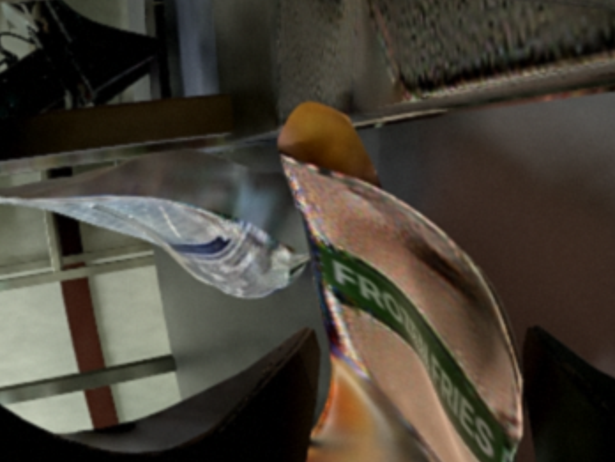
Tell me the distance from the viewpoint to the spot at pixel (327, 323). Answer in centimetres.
25 cm
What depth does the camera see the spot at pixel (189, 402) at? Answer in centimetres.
10 cm
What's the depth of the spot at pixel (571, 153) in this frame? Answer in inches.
6 in
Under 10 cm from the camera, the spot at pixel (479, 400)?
Nope
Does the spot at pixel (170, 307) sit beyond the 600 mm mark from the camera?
Yep
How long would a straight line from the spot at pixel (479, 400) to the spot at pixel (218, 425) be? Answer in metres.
0.08 m
